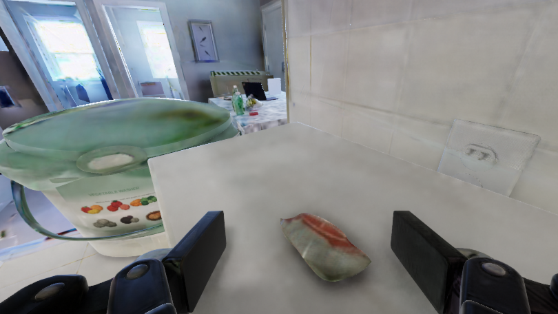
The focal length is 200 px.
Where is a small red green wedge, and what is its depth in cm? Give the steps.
Pixel: (315, 246)
Edge pixels: (305, 261), (338, 228)
Apparent size = √((338 − 305)² + (261 − 228)²) = 47 px
Physical size ≈ 2.6 cm
Depth = focal length × physical size ÷ apparent size = 200 × 2.6 ÷ 47 = 11.1 cm
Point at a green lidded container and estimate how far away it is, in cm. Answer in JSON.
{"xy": [18, 170], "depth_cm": 25.9}
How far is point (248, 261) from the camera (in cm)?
11.4
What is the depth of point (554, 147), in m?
0.18
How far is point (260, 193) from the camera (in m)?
0.17
